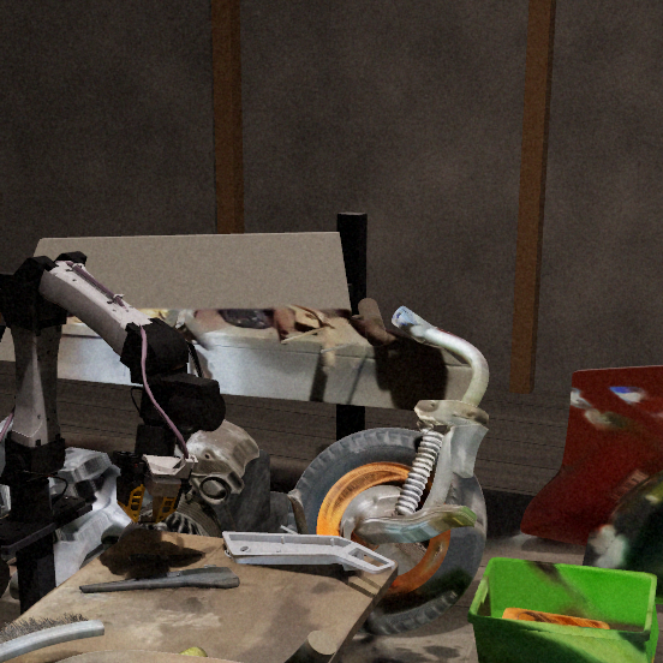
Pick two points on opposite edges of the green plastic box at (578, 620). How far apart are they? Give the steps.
True span: about 34.7 cm
Endpoints: (469, 608), (658, 629)
Apparent span = sqrt((658 - 469)^2 + (629 - 608)^2) = 190 px
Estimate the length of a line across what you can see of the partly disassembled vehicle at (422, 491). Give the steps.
True span: about 31.8 cm
Endpoints: (335, 442), (486, 528)
Apparent span = sqrt((486 - 335)^2 + (528 - 442)^2) = 174 px
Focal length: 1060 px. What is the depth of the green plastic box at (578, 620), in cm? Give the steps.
Depth = focal length * true span / apparent span = 1060 * 34.7 / 190 = 193.6 cm
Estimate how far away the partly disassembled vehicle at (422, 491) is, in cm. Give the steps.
Depth = focal length * true span / apparent span = 1060 * 31.8 / 174 = 193.7 cm
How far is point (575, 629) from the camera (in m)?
1.77
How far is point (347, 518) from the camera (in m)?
1.95
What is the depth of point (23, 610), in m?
1.79
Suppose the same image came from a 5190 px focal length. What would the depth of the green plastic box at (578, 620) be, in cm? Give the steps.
Depth = focal length * true span / apparent span = 5190 * 34.7 / 190 = 947.9 cm
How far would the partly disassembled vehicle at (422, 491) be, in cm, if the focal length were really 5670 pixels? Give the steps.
Depth = focal length * true span / apparent span = 5670 * 31.8 / 174 = 1036.2 cm
